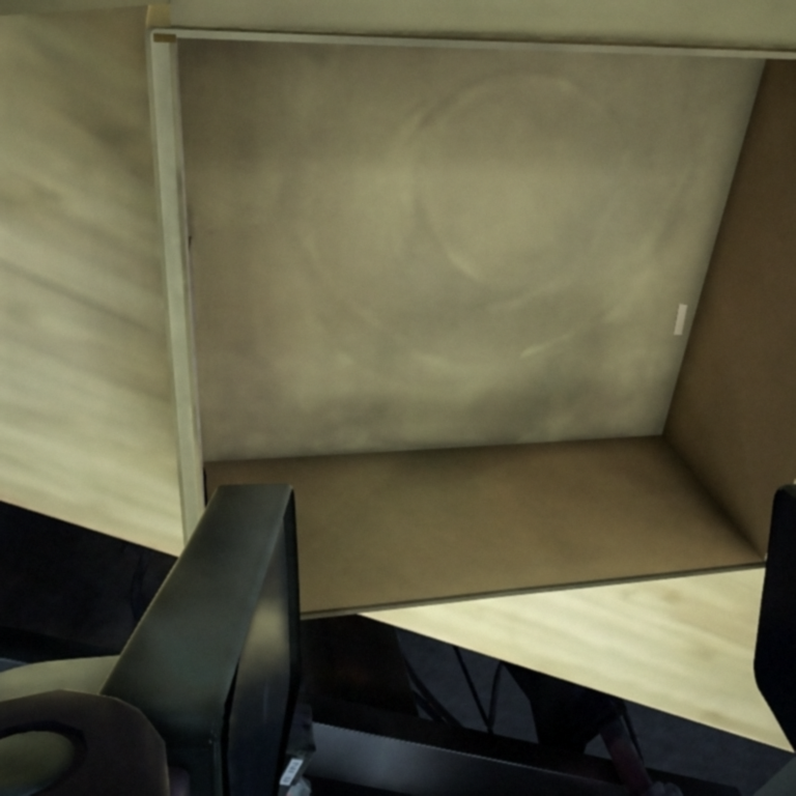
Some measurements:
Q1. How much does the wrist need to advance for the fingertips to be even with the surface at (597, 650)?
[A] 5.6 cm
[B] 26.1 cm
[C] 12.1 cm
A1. [B]

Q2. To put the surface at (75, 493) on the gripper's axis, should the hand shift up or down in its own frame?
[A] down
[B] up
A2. [A]

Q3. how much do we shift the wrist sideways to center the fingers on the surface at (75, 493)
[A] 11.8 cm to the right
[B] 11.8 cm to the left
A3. [B]

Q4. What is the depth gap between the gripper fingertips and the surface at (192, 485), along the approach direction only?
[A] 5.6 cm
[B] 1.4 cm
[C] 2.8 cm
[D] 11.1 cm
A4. [D]

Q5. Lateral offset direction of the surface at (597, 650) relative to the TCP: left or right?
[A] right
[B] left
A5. [A]

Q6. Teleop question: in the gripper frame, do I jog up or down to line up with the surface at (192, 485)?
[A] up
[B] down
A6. [B]

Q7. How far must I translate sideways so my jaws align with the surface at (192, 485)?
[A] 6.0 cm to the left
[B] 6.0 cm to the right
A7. [A]

